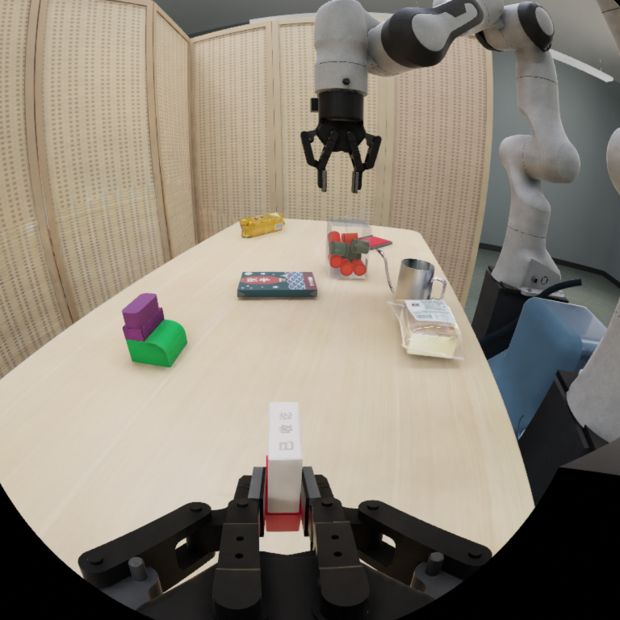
the purple toy block at 134,316 from fingertips, gripper axes:
18.3cm to the left, 9.8cm up and 22.2cm forward
three-part end effector move to the green toy block at 170,335:
14.7cm to the left, 7.3cm up and 26.4cm forward
the bread at 433,333 forward distance from tips along the gripper's pointing direction:
24.0cm
finger alignment to the bread at 433,333:
20.9cm to the right and 7.4cm up
